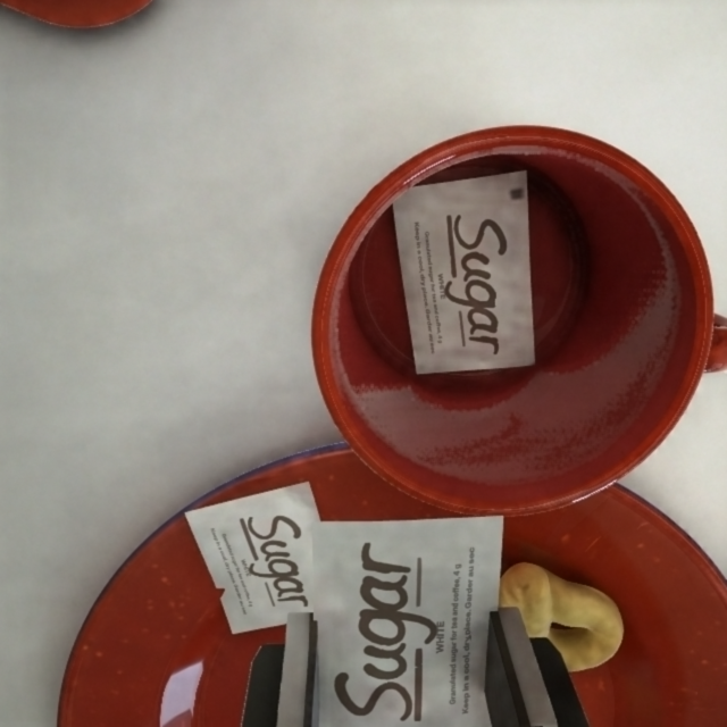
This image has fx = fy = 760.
How far to the side of the end effector does the white packet near (437, 253) lie? Use centimeters. Answer: Right: 1.4 cm.
Up or down from the gripper's aim in the wrist cam: how far to the white packet near (437, 253)? Use centimeters. Answer: Up: 6.7 cm.
How much further along its pointing direction must the tool tip go to reach the level of the white packet near (437, 253)? Use centimeters. Answer: 9.6 cm.
